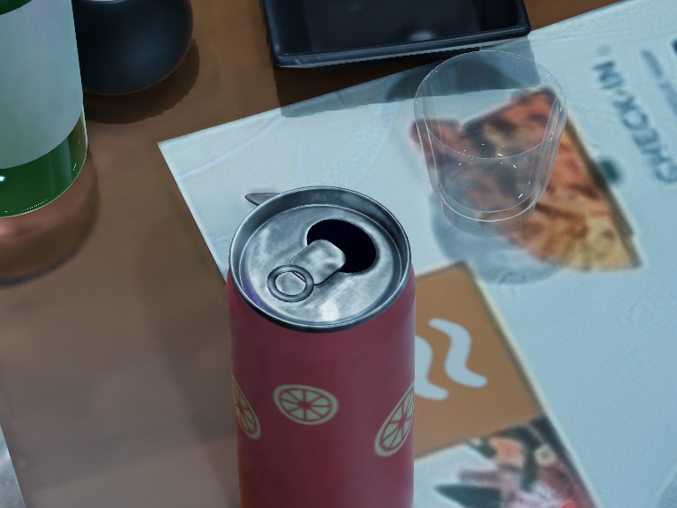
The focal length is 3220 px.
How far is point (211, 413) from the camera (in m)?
1.10
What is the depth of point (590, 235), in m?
1.16
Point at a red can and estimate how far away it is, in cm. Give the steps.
Location: (299, 318)
Edge pixels: (232, 385), (414, 385)
Size in pixels = 414 - 232 = 182 px
Real size ~ 5.6 cm
Depth = focal length * real size / size in pixels = 3220 * 5.6 / 182 = 99.1 cm
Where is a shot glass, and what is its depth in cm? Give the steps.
Location: (488, 179)
Edge pixels: (477, 51), (517, 228)
Size in pixels = sqrt((517 - 477)**2 + (228 - 51)**2) = 181 px
Real size ~ 6.5 cm
Depth = focal length * real size / size in pixels = 3220 * 6.5 / 181 = 115.6 cm
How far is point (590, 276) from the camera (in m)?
1.14
